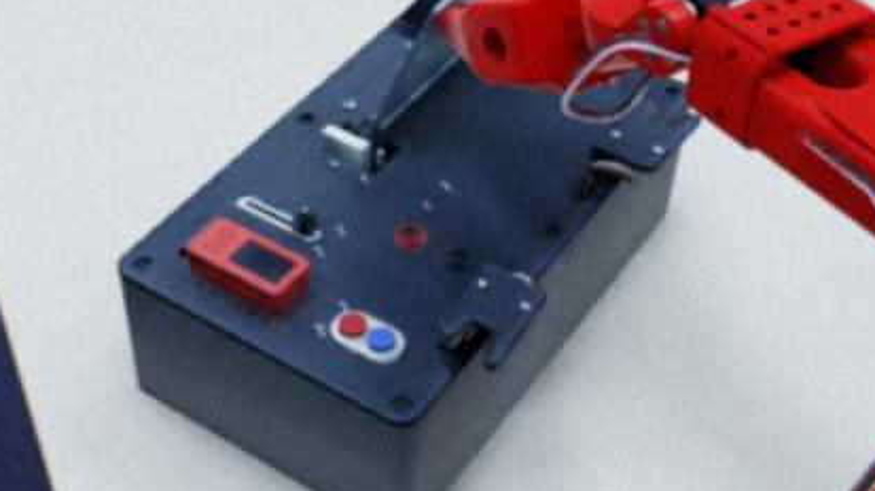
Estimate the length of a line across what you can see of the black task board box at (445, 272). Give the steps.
True size ≈ 17.3 cm
Edge pixels: (294, 106), (540, 376)
Apparent size = √((540 − 294)² + (376 − 106)²) = 365 px
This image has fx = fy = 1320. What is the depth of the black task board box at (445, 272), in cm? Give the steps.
Distance from the camera = focal length × true size / apparent size = 1320 × 17.3 / 365 = 62.6 cm
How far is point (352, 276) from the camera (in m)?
0.560
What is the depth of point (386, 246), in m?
0.572
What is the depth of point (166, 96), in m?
0.769
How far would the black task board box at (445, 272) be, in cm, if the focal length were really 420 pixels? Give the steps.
Distance from the camera = focal length × true size / apparent size = 420 × 17.3 / 365 = 19.9 cm
